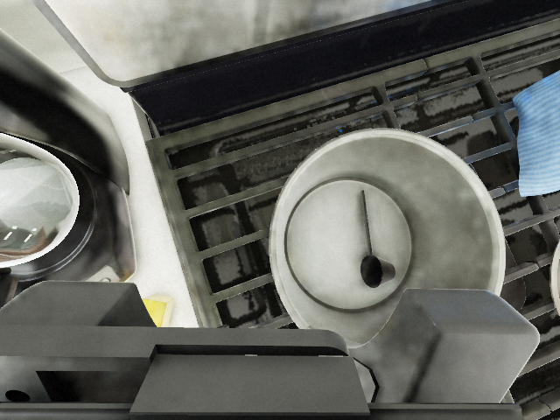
> how far left or right do the fingers have to go to be in line with the dark coffee scoop
Spell it out.
right: one hundred sixteen millimetres
> how far left or right do the fingers have to go to be in line with pixel (5, 82)
Spell it out.
left: one hundred eighty-six millimetres
> how far left or right do the fingers have to go to be in line with pixel (212, 92)
Spell it out.
left: seventy-one millimetres
> how far left or right do the fingers have to go to be in line with pixel (341, 103)
Spell it out.
right: one hundred two millimetres
> Let me know the depth of the dark coffee scoop. Spell it out.
two hundred ninety millimetres
> What forward advance puts the fingertips level with pixel (5, 82)? Spell it out.
ninety-six millimetres
> camera view, up or down, to get the fingers pointed at pixel (212, 92)
up
> Figure out if the end effector must move up or down in its own image frame to point at pixel (341, 103).
up
